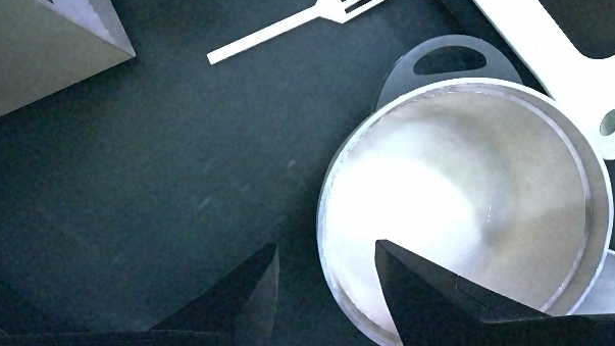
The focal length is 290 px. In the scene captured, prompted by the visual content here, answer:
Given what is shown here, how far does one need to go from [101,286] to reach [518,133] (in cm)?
24.4

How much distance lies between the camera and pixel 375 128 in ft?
0.531

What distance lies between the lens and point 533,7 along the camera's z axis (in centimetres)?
12.7

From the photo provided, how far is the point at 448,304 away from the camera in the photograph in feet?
0.204

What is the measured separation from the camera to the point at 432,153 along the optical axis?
16.6 centimetres

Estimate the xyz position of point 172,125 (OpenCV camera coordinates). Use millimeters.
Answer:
(-77, -28, 163)

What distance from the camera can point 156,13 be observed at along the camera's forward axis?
0.155m

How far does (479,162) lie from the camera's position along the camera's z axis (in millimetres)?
167

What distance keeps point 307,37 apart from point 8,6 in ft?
0.393

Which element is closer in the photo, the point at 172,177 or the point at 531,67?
the point at 531,67

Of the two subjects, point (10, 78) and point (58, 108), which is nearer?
point (10, 78)

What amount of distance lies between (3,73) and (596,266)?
26.0 centimetres

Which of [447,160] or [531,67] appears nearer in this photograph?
[531,67]

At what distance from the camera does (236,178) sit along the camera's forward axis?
0.550 feet

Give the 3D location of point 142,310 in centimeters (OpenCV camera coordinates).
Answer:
(-10.2, 8.5, 17.7)

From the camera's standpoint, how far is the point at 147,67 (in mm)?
159

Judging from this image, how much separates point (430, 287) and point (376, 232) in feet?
0.339

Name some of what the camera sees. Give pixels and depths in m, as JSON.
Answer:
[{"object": "toy fork", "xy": [329, 0], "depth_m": 0.154}]
